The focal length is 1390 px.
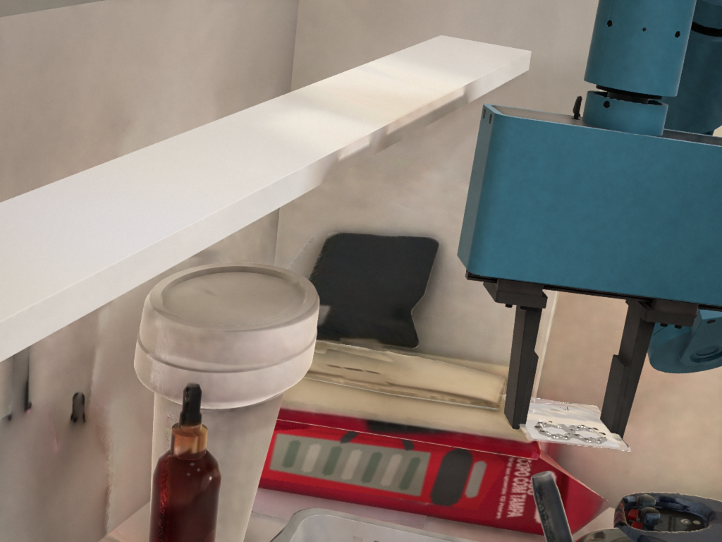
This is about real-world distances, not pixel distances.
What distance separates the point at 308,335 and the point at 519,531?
265 mm

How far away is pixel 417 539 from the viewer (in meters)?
0.939

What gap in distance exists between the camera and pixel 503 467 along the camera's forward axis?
108.8 centimetres

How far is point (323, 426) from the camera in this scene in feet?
3.617

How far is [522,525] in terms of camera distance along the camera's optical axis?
3.612 feet

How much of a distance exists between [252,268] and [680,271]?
400mm

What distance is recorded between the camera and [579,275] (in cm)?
71.4

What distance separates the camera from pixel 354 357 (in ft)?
3.808

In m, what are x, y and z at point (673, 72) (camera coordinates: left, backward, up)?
(-0.157, -0.697, 0.100)

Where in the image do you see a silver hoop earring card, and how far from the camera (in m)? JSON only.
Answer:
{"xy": [548, 416], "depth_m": 0.762}

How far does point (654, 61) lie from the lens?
0.689 meters

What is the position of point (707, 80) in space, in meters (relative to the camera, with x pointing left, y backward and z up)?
(-0.198, -0.791, 0.109)

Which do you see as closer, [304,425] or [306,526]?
[306,526]

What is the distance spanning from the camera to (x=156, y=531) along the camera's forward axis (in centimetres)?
89.5

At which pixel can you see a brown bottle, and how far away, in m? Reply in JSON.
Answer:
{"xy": [180, 500], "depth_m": 0.881}

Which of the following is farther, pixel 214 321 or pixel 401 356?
pixel 401 356

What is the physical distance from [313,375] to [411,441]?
97 mm

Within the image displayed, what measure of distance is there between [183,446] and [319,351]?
11.77 inches

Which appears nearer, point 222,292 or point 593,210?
point 593,210
